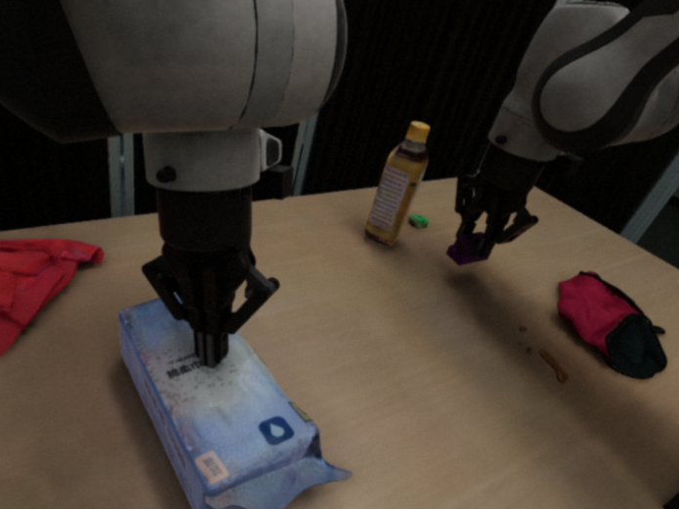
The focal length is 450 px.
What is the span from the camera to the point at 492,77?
3.687ft

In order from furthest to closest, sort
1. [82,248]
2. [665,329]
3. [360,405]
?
[665,329] → [82,248] → [360,405]

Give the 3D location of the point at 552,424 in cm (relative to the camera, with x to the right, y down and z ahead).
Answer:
(24.0, 19.5, 55.1)

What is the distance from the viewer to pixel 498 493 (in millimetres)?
463

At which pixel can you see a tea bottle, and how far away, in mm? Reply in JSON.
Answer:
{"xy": [400, 172], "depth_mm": 697}

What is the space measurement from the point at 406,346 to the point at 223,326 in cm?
29.0

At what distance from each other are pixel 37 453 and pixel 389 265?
0.52 m

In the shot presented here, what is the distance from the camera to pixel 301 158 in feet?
4.26

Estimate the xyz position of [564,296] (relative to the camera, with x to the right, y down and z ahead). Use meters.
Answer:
(0.348, 0.064, 0.751)

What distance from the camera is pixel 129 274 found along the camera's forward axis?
1.871 ft

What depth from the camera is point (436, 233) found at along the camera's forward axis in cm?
85.3

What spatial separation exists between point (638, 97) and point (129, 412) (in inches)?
21.69

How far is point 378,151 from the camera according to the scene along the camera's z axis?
4.105ft

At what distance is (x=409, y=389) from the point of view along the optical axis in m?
0.54

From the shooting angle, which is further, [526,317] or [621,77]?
[526,317]

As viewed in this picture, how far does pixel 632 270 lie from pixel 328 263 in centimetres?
60.0

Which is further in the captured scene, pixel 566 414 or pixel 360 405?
pixel 566 414

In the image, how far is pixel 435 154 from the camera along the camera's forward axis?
48.98 inches
